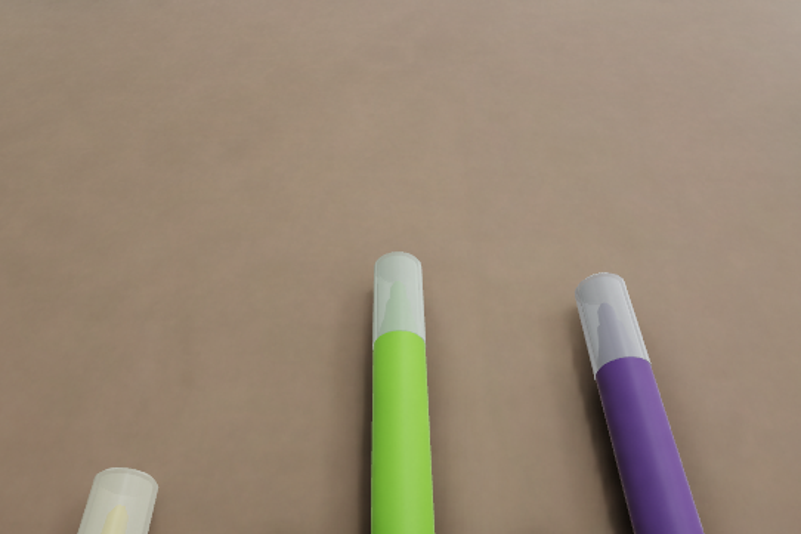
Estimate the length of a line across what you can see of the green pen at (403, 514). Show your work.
True size ≈ 1.5 cm
Edges: (371, 514), (433, 514)
Apparent size = 433 - 371 = 62 px
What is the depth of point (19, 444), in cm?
19.0
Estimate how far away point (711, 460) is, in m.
0.186
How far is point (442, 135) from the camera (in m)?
0.284
